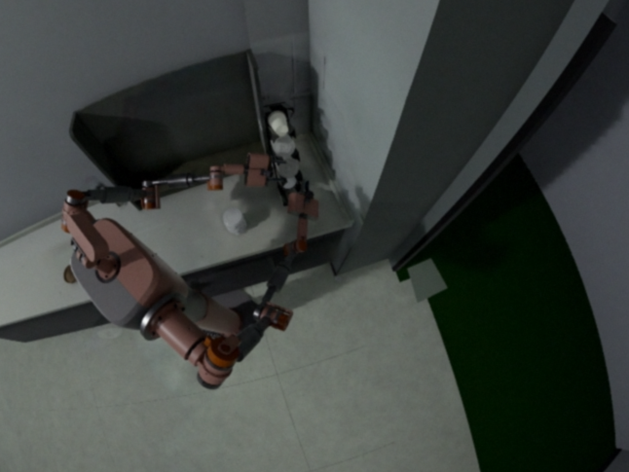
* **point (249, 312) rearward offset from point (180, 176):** 0.968 meters.
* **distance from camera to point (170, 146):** 1.324 meters.
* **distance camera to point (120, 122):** 1.052 meters.
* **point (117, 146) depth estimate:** 1.164 meters.
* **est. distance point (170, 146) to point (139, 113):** 0.277 meters.
